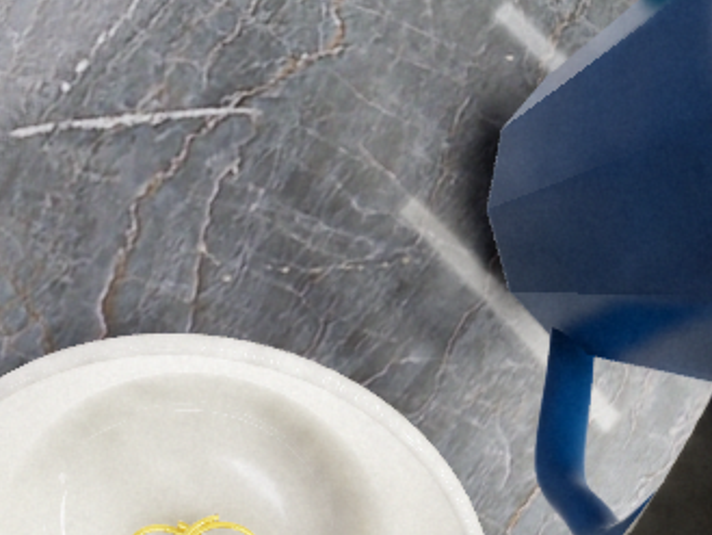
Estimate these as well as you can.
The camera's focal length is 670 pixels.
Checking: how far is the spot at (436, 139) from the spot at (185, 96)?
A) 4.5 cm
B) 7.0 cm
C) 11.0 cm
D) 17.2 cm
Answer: B
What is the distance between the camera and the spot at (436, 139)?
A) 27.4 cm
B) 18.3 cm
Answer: B
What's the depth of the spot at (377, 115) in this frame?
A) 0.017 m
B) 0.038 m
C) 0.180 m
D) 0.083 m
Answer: C
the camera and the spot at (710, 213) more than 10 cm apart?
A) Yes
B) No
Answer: B
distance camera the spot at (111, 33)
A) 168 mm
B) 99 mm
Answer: A
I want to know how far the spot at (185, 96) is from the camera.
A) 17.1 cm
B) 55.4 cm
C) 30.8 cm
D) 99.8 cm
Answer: A
